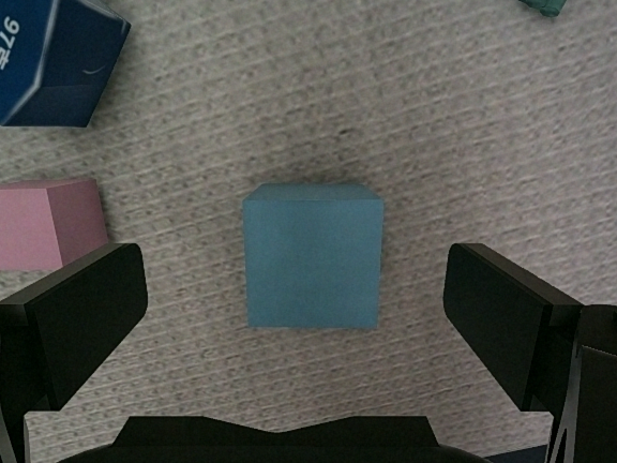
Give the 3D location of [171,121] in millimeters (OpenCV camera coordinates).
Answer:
(-66, -53, 159)

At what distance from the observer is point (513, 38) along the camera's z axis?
0.15 meters

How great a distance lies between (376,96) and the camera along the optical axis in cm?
15.6

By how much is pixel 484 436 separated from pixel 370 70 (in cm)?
21.8

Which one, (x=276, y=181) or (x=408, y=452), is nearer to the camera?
(x=408, y=452)

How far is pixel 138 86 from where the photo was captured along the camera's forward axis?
0.511 ft

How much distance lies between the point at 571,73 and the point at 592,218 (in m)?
0.07

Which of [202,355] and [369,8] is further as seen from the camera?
[202,355]

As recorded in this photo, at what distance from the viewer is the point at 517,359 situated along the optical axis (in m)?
0.06

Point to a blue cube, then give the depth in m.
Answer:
[313, 266], 0.124 m

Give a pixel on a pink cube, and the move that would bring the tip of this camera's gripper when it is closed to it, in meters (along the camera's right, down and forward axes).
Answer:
(68,226), offset (-0.102, -0.013, 0.045)

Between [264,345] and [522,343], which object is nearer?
[522,343]

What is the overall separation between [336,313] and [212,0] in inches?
5.71

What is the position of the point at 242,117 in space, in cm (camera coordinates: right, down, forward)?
(-3.2, -5.4, 15.9)

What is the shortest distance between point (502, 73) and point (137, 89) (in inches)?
6.67

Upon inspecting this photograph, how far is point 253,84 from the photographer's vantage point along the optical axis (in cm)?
15.5

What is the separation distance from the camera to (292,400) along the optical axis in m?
0.20

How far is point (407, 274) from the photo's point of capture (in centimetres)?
17.7

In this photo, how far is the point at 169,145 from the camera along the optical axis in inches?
6.38
